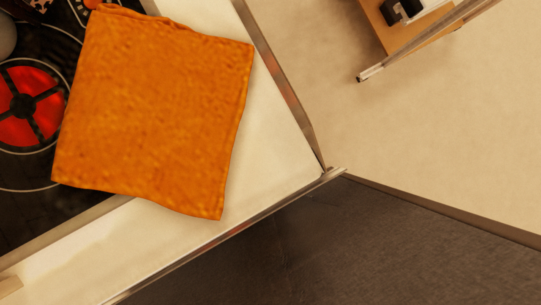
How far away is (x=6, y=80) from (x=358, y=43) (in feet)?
2.851

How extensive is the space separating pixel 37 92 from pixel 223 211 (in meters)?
0.138

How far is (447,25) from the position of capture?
564mm

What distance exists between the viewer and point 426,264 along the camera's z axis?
0.307 metres

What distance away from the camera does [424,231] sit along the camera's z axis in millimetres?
363

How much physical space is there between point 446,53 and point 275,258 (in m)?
0.802

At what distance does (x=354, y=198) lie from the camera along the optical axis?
57.4cm

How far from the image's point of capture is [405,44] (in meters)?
0.698

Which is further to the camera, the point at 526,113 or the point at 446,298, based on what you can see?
the point at 526,113

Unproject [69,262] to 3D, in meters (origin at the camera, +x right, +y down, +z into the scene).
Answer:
(-0.128, 0.070, 0.205)

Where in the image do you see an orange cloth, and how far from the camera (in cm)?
[177,154], 19.6 cm

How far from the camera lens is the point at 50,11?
0.202 metres

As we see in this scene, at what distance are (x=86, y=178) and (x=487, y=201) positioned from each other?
1.052 m

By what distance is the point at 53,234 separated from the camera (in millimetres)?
200

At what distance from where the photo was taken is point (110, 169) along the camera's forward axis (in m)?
0.194

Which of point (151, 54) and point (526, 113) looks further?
point (526, 113)

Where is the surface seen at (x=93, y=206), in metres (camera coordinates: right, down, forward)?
(-0.111, 0.034, 0.202)

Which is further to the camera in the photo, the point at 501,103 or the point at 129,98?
the point at 501,103
